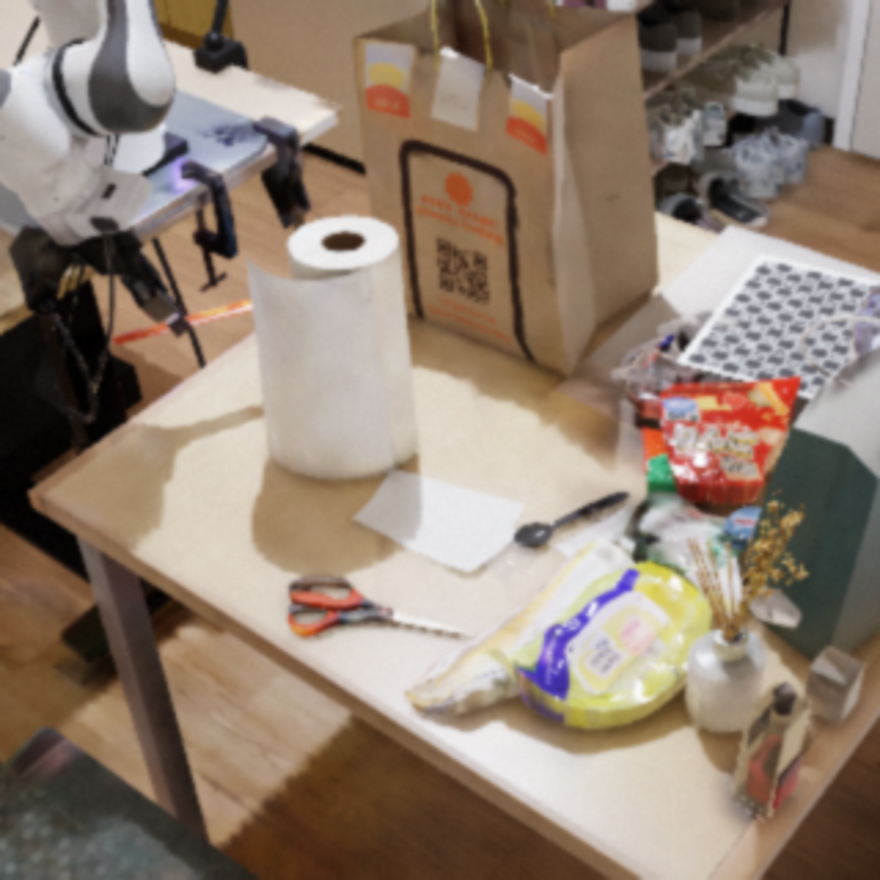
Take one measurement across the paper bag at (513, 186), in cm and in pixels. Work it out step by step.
True span ~ 34.7 cm
Edges: (368, 201), (651, 172)
Span in the image = sqrt((651 - 368)**2 + (201 - 172)**2) = 284 px
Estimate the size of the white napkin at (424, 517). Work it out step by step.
True span ~ 16.8 cm
Edges: (369, 502), (509, 541)
Span in the image = sqrt((509 - 369)**2 + (541 - 502)**2) = 145 px
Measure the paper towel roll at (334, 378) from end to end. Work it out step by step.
True span ~ 29.7 cm
Edges: (319, 220), (345, 478)
Span in the image = sqrt((345 - 319)**2 + (478 - 220)**2) = 259 px
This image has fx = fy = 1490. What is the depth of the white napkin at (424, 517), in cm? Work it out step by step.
Distance from the camera = focal length * true span / span in the image = 1490 * 16.8 / 145 = 172.6 cm
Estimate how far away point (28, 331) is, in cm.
293.7
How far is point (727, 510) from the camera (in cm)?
162.2
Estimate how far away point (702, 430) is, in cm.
163.6
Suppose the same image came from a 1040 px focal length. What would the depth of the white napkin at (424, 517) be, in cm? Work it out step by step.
Distance from the camera = focal length * true span / span in the image = 1040 * 16.8 / 145 = 120.5 cm
